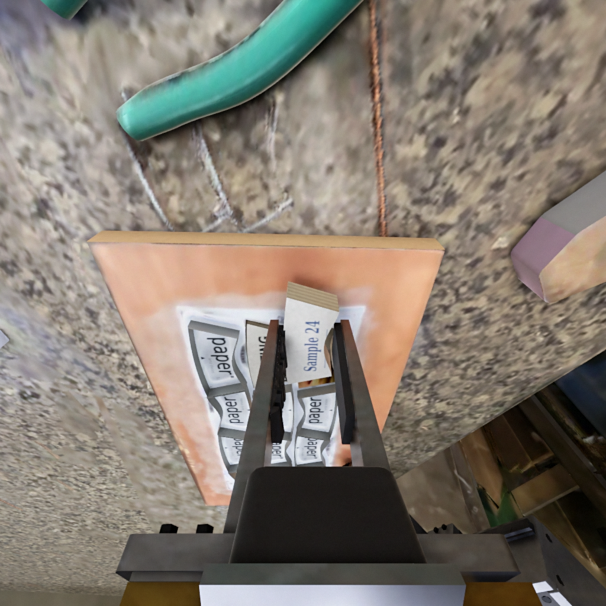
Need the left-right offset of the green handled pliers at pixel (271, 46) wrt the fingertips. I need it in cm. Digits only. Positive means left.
+1.2
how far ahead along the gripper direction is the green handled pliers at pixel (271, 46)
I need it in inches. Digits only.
0.5
